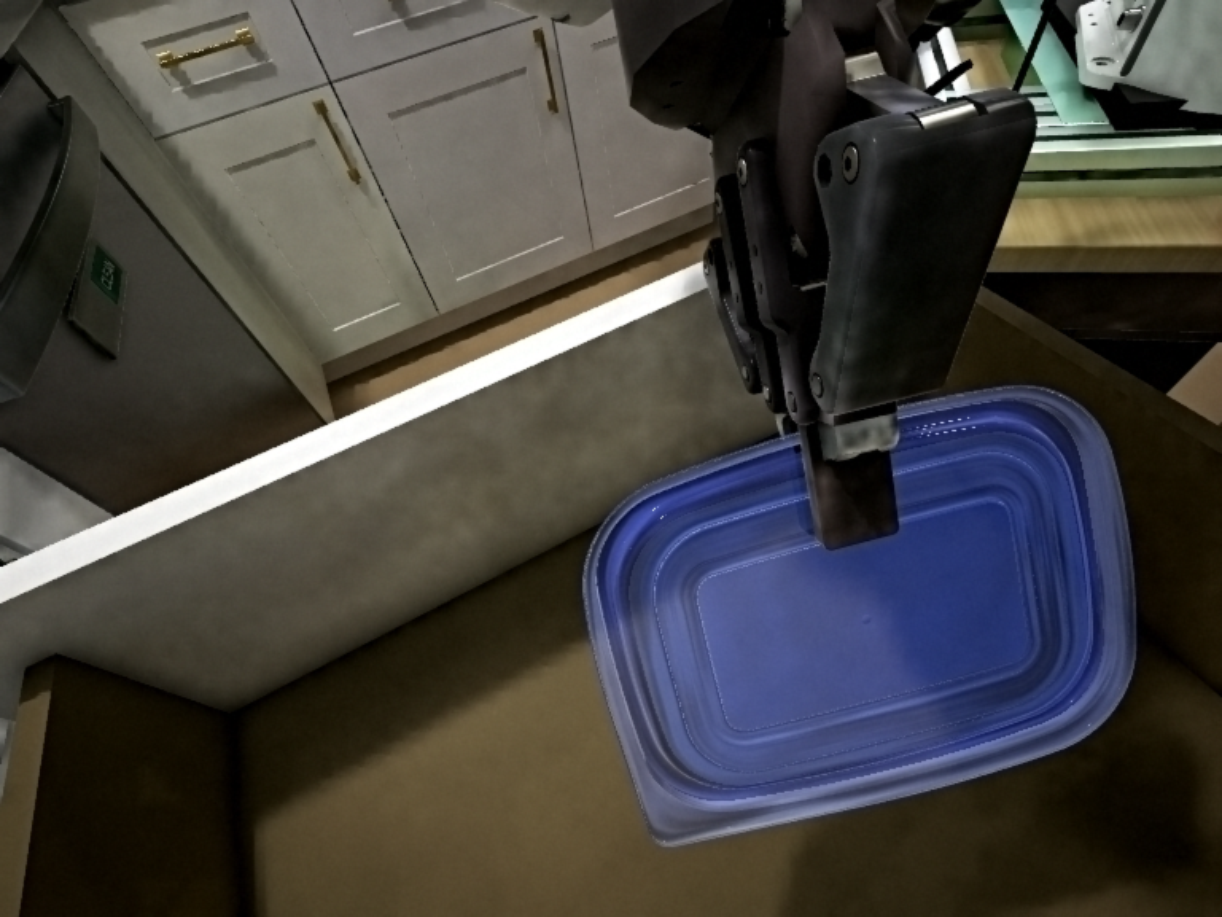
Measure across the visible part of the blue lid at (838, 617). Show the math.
Physical size ≈ 16.6 cm
Opposite edges: (598, 679), (1129, 542)
Size in pixels = √((1129 - 598)² + (679 - 542)²) = 548 px
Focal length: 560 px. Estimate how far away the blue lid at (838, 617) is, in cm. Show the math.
Depth = focal length · physical size / size in pixels = 560 · 16.6 / 548 = 17.0 cm
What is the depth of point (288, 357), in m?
1.19
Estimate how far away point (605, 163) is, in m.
1.41
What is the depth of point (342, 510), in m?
0.25
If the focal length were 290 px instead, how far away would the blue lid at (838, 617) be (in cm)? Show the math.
Depth = focal length · physical size / size in pixels = 290 · 16.6 / 548 = 8.8 cm
